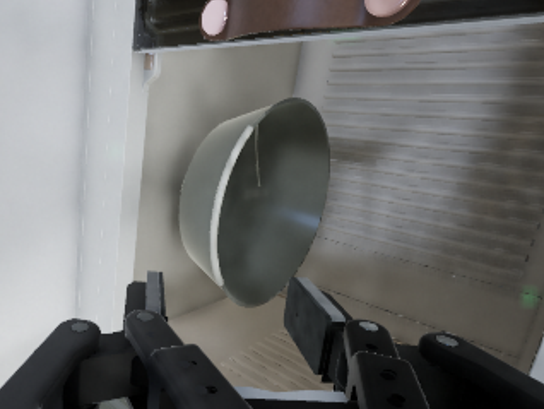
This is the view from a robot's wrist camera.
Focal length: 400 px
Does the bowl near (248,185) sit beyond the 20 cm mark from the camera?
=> yes
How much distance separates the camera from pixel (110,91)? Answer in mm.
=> about 244 mm
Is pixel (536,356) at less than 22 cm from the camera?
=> yes
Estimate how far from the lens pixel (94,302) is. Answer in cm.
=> about 27.1 cm
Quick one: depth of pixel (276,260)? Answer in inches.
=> about 16.4 in
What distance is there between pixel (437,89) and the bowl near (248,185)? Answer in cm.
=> about 17.8 cm
